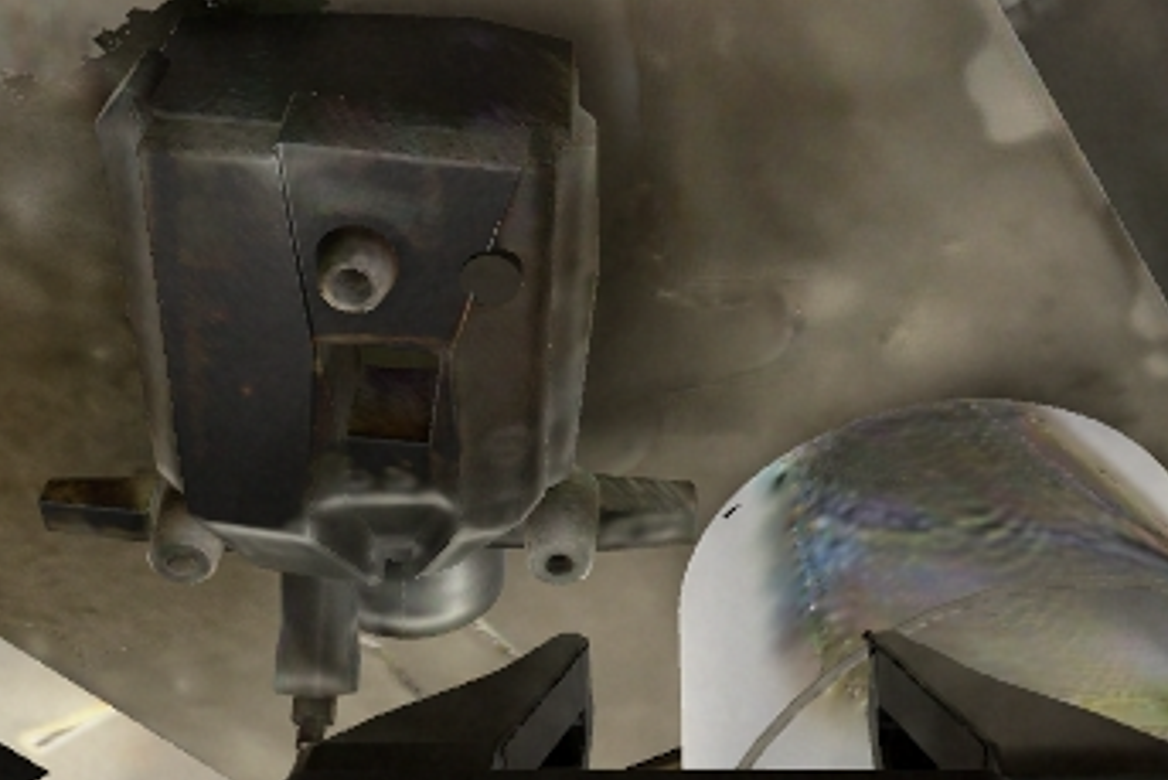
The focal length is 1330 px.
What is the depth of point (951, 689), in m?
0.153
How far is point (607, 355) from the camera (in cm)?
35.1
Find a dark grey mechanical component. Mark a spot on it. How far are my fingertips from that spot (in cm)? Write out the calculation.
Where the fingertips would meet: at (730, 667), depth ~ 20.0 cm
Dark grey mechanical component: at (372, 229), depth ~ 24.8 cm
Ahead = object depth - fingertip depth = 24.8 - 20.0 = 4.8 cm
Right of the fingertips ~ -6.6 cm
Down from the fingertips ~ -7.3 cm
Straight-line distance = sqrt(ahead**2 + right**2 + down**2) = sqrt(4.8**2 + (-6.6)**2 + (-7.3)**2) = 10.9 cm
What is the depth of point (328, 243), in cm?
24.5
